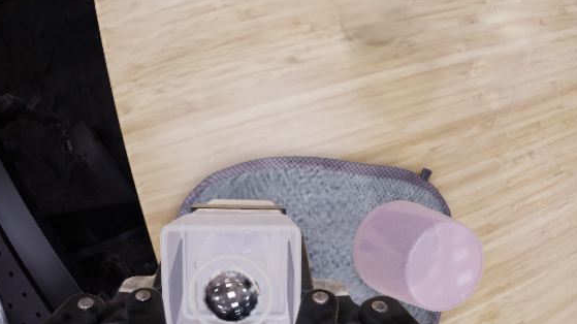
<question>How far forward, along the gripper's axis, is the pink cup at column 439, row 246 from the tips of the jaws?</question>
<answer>3.8 centimeters</answer>
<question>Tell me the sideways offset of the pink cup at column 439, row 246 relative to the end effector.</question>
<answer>right by 11.5 centimeters</answer>
